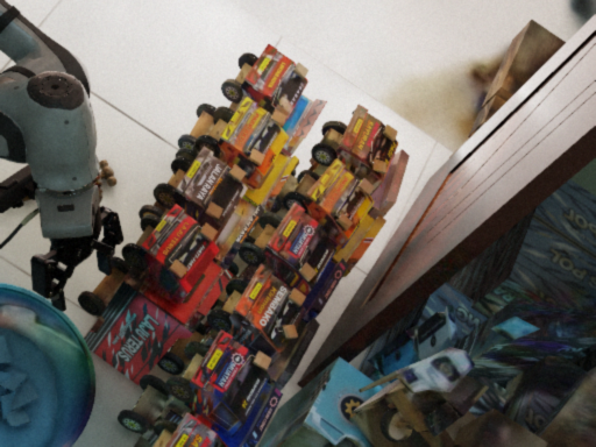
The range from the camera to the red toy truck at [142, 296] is 1.9 m.
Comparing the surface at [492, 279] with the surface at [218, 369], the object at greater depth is the surface at [492, 279].
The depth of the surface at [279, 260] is 2.0 m.
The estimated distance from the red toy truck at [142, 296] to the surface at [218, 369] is 0.2 m.
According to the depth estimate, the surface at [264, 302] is 1.9 m from the camera.
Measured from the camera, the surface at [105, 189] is 2.3 m away.
